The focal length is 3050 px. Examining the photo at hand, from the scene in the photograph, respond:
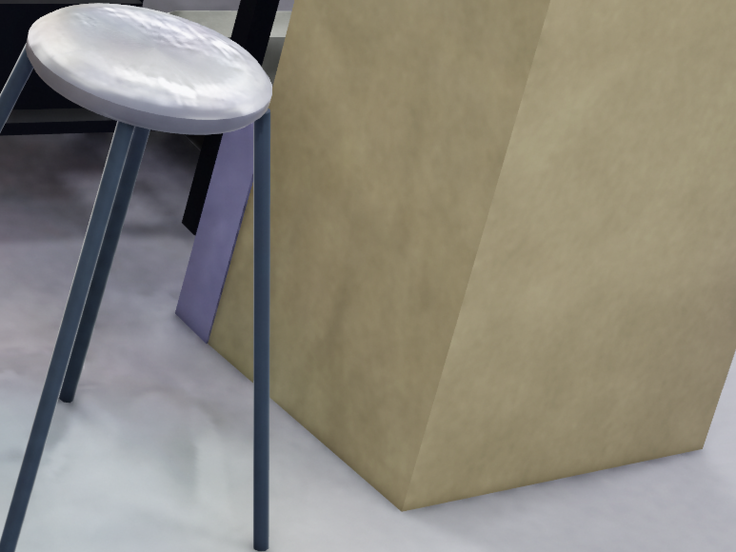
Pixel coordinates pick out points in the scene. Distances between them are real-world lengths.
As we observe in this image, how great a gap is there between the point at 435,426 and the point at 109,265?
0.486 m

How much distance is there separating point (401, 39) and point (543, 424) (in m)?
0.590

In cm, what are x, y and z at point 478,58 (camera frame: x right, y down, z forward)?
(14.1, -27.9, 390.5)

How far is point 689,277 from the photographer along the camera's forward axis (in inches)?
168.10

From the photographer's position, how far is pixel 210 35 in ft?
12.245

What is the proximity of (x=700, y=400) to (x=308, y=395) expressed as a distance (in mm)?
603

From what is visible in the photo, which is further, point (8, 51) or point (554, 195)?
point (8, 51)

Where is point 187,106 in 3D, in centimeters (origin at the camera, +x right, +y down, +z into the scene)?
(-21.0, -19.7, 353.9)

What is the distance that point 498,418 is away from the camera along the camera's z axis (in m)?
4.142

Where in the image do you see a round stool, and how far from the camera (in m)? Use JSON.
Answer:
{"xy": [112, 54], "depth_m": 3.597}

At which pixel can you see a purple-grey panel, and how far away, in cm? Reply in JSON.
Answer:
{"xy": [231, 154], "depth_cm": 429.8}

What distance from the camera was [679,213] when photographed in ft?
13.722

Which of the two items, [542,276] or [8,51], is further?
[8,51]

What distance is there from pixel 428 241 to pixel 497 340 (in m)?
0.168

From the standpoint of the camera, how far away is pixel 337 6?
4099 mm

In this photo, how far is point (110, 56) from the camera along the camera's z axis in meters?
3.591

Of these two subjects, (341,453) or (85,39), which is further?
(341,453)

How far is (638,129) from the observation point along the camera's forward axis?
13.240 ft

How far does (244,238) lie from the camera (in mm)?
4297
